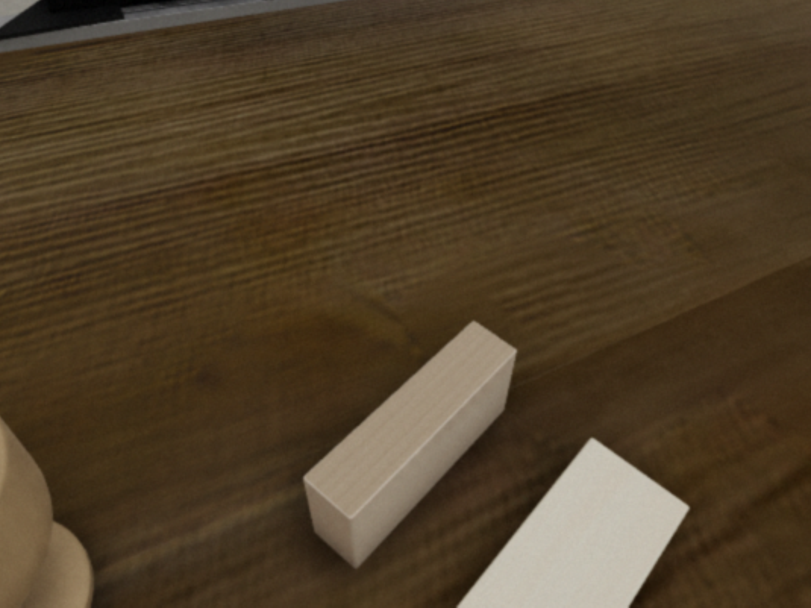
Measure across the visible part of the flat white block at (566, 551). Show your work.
True size ≈ 3.0 cm
Opposite edges: (526, 519), (630, 602)
Apparent size = √((630 − 526)² + (602 − 519)²) = 133 px
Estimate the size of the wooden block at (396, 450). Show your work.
True size ≈ 6.5 cm
Opposite edges: (318, 535), (500, 339)
Apparent size = √((500 − 318)² + (535 − 339)²) = 267 px
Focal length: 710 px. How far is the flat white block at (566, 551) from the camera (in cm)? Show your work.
Distance = focal length × true size ÷ apparent size = 710 × 3.0 ÷ 133 = 16.0 cm
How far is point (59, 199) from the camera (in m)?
0.243
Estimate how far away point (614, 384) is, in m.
0.218
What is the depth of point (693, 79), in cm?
34.3
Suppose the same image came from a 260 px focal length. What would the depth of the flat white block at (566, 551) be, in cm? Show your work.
Distance = focal length × true size ÷ apparent size = 260 × 3.0 ÷ 133 = 5.9 cm
